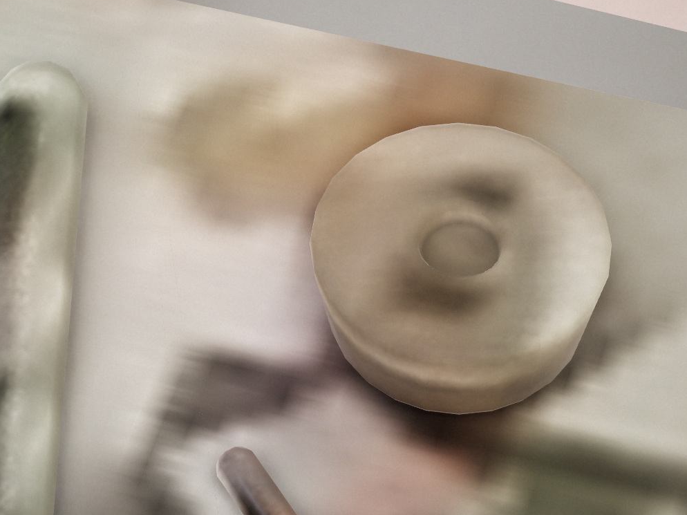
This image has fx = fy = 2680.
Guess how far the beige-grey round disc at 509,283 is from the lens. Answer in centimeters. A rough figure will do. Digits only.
55
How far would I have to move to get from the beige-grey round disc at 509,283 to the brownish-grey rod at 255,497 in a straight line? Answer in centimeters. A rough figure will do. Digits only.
7
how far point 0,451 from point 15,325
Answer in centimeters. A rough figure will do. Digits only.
3
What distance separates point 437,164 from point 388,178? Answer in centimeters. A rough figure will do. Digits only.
1
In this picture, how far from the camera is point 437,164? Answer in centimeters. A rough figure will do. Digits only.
57
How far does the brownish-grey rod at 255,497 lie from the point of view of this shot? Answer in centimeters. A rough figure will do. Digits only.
54
